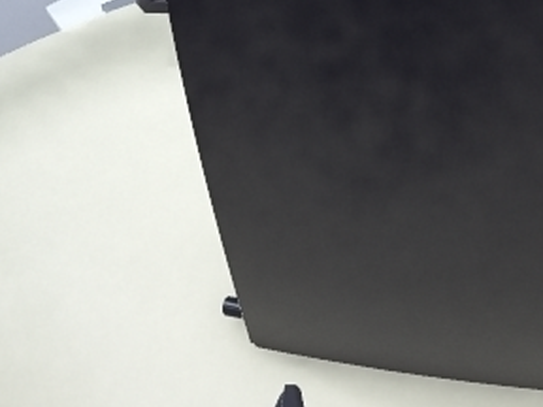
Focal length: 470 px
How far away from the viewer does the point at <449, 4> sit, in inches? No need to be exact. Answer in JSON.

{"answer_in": 3}

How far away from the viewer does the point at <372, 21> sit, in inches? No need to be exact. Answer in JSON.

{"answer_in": 3}

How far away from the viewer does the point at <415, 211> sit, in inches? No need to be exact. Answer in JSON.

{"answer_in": 5}

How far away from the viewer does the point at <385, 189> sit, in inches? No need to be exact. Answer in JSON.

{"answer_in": 4}

